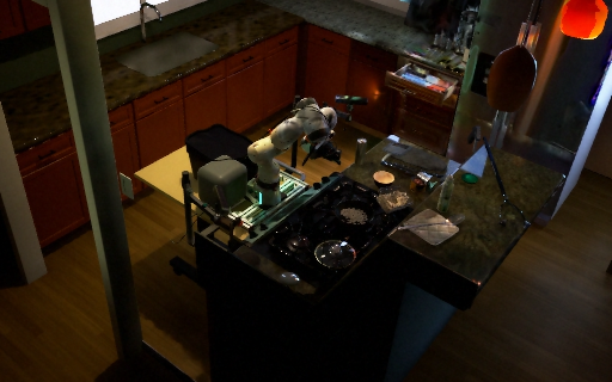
### Can you tell how far the light quilted pot holder located at (435, 232) is from the camera (metres)? Tell me briefly.
2.88 meters.

### Can you estimate how far the light quilted pot holder located at (435, 232) is from the clear glass lid located at (332, 250) (metres)? Tell me briefly.
Close to 0.48 meters.

### depth from camera for the clear glass lid located at (332, 250)
Measure in metres. Tell me briefly.
About 2.86 meters from the camera.

### what depth is point (57, 326) at
Measure in metres. Tell me briefly.
Maybe 3.69 meters.

### Say the depth of point (326, 207). Measure in metres. Tell me briefly.
That's 3.26 meters.

### Straight-line distance, point (163, 234) to point (326, 207) (metres)? Tell me briefly.
Somewhere around 1.60 meters.

### how far apart point (14, 203) and point (146, 119)
Measure in metres. Tell me briefly.
They're about 1.07 meters apart.

### Distance from camera: which is greater, point (428, 198) or point (146, 119)? Tell me briefly.
Point (146, 119) is the more distant one.

